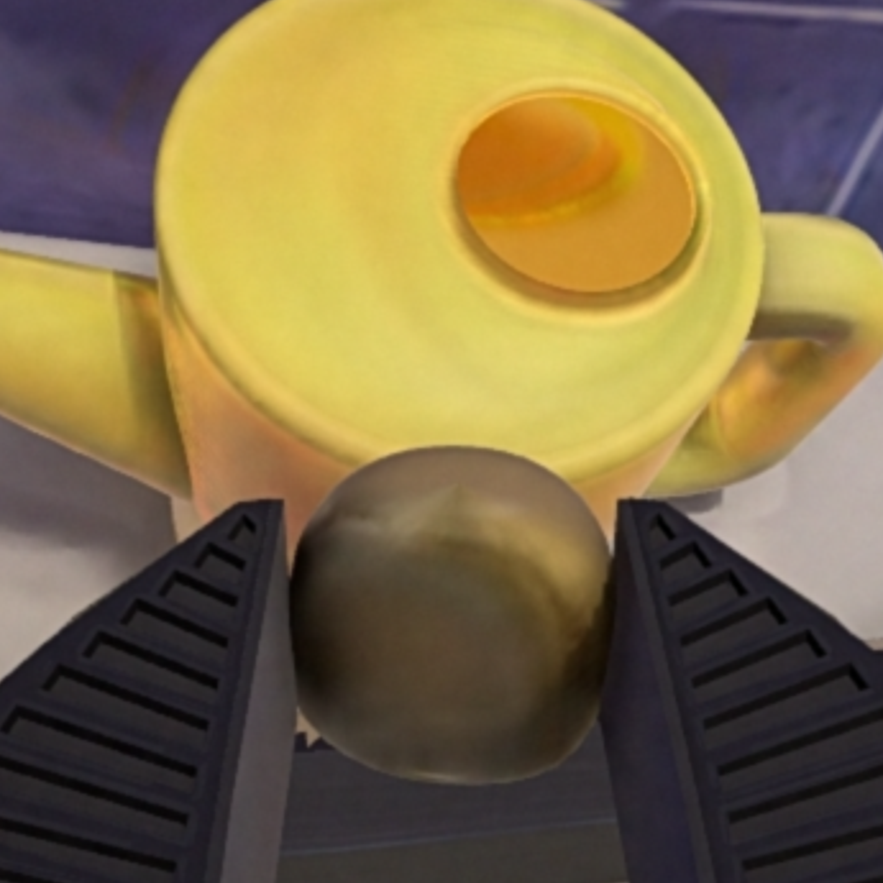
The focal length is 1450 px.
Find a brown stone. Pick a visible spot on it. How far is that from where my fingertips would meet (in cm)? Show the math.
Where the fingertips would meet: pixel (449, 615), depth ≈ 14.0 cm
Brown stone: pixel (433, 669), depth ≈ 13.0 cm
Forward = object depth - fingertip depth = 13.0 - 14.0 = -1.0 cm
Right of the fingertips ≈ -0.2 cm
Down from the fingertips ≈ 0.4 cm
Distance = √(forward² + right² + down²) = √((-1.0)² + (-0.2)² + 0.4²) = 1.1 cm
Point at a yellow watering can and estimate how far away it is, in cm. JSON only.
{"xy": [331, 200], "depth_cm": 22.1}
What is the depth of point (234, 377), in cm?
20.9
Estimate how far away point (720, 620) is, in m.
0.119
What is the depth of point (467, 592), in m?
0.123
